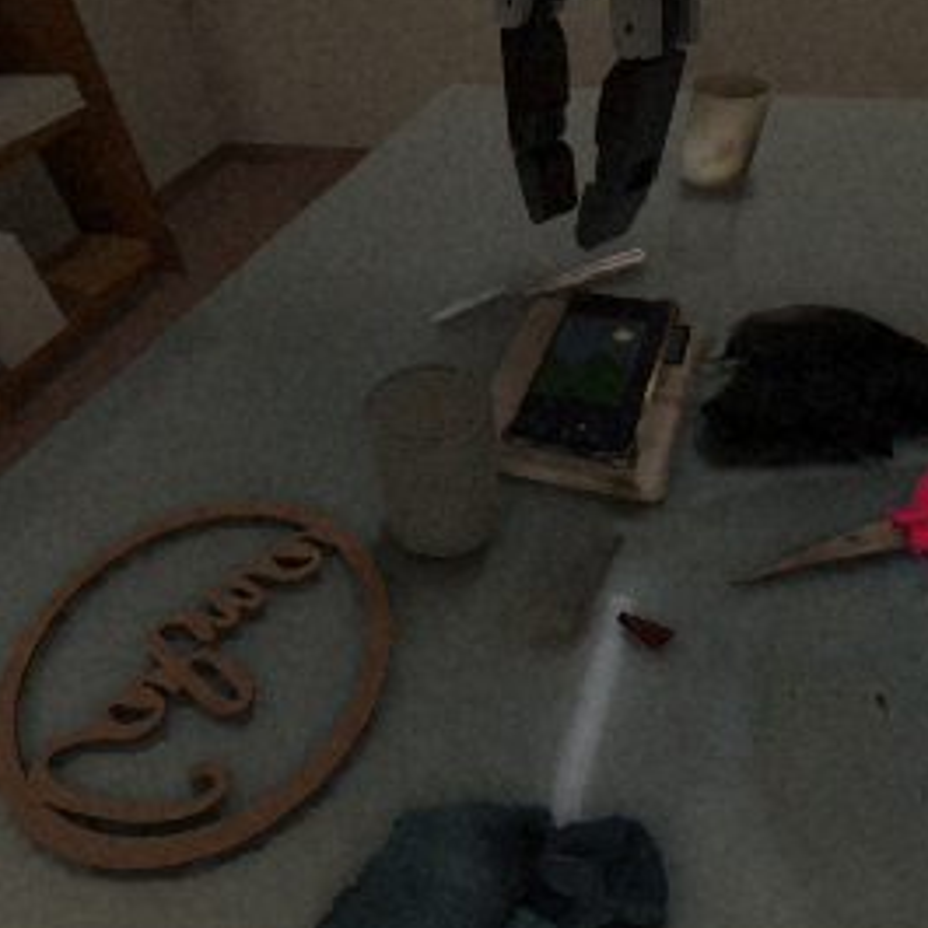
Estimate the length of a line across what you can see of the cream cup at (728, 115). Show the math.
Physical span ~ 10.3 cm
Edge pixels: (720, 188), (734, 74)
Span in pixels = sqrt((734 - 720)**2 + (188 - 74)**2) = 115 px
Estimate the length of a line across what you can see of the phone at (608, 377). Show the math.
Physical span ~ 7.7 cm
Edge pixels: (539, 357), (654, 390)
Span in pixels = sqrt((654 - 539)**2 + (390 - 357)**2) = 120 px
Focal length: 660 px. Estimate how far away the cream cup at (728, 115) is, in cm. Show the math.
Distance = focal length * physical span / span in pixels = 660 * 10.3 / 115 = 59.1 cm
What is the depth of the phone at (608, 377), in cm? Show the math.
Distance = focal length * physical span / span in pixels = 660 * 7.7 / 120 = 42.4 cm
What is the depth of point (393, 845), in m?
0.254
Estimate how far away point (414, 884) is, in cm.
23.7
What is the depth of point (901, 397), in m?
0.383
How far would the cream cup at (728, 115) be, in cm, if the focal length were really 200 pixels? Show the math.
Distance = focal length * physical span / span in pixels = 200 * 10.3 / 115 = 17.9 cm
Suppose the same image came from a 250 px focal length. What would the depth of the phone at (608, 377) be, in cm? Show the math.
Distance = focal length * physical span / span in pixels = 250 * 7.7 / 120 = 16.0 cm
